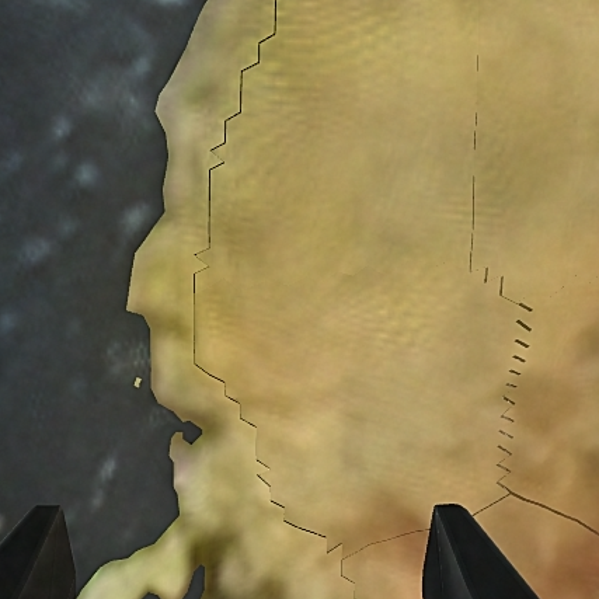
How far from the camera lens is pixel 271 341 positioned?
0.714 feet

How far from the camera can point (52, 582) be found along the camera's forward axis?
3.77 inches

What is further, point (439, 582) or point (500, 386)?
point (500, 386)

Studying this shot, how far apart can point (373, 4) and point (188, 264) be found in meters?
0.070

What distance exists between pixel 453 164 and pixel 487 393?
0.054 metres

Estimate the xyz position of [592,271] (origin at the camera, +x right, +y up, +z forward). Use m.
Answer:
(0.068, 0.006, 0.223)

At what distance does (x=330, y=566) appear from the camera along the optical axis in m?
0.240

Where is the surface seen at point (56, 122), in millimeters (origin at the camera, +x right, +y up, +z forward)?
(-51, 37, 201)

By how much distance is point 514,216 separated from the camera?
210 millimetres

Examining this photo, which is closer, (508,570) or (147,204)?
(508,570)

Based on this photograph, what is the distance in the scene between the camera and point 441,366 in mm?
215

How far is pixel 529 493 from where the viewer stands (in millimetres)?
231

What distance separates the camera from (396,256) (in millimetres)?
221

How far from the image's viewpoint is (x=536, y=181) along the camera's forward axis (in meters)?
0.211

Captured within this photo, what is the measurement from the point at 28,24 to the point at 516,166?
0.107 m

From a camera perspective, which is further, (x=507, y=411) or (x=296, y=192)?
(x=507, y=411)

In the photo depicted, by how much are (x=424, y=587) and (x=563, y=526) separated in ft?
0.460

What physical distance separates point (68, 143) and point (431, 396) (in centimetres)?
9.8

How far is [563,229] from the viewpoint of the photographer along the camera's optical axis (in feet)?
0.717

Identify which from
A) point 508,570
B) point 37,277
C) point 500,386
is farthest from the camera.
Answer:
point 500,386

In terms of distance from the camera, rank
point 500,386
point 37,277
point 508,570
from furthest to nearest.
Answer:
1. point 500,386
2. point 37,277
3. point 508,570

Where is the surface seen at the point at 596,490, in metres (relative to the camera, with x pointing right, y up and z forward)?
(0.075, -0.049, 0.240)

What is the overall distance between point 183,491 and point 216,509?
0.010 meters
